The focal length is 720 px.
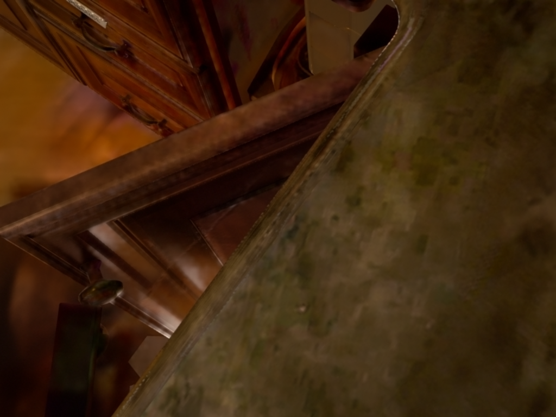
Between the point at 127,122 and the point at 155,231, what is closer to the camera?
the point at 155,231

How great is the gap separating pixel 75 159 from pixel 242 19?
0.684m

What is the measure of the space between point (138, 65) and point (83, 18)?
0.301 feet

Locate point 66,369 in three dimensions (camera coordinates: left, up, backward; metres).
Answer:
(0.337, -0.257, -1.141)

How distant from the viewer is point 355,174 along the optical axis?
336mm

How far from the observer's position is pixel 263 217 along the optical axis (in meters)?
0.339

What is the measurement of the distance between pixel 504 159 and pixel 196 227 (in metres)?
0.249

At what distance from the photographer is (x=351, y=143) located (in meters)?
0.342

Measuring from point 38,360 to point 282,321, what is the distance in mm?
1055

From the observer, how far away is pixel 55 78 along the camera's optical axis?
1444mm

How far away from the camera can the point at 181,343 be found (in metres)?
0.319

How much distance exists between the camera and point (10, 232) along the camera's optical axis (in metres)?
0.405

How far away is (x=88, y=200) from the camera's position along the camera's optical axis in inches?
16.06

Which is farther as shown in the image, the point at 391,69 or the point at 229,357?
the point at 391,69

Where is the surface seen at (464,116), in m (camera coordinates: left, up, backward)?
(-0.089, 0.044, -0.341)

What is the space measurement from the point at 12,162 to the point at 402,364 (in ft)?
4.052

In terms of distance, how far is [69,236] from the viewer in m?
0.432

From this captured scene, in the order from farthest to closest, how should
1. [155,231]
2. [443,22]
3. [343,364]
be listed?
1. [155,231]
2. [443,22]
3. [343,364]

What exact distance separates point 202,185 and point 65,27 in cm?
67.7

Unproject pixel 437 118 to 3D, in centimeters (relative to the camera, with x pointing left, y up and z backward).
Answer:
(-7.6, 4.3, -34.2)

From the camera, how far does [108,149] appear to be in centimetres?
138.1

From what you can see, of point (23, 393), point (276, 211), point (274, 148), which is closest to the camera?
point (276, 211)
